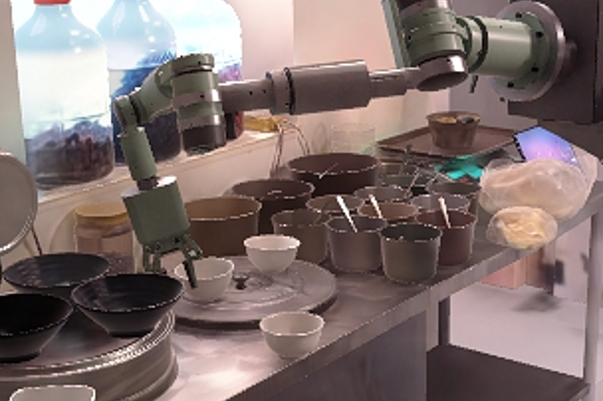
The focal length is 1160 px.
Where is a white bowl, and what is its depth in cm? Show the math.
Position in the image: (282, 334)
Opposite edges: (264, 336), (319, 336)
Size in the image = 319 - 264 = 55 px
Real size ≈ 9.5 cm
Distance from the camera = focal length × real size / size in the image = 1160 × 9.5 / 55 = 200.4 cm
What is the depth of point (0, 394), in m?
1.773
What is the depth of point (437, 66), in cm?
175.8
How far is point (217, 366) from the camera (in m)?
2.015
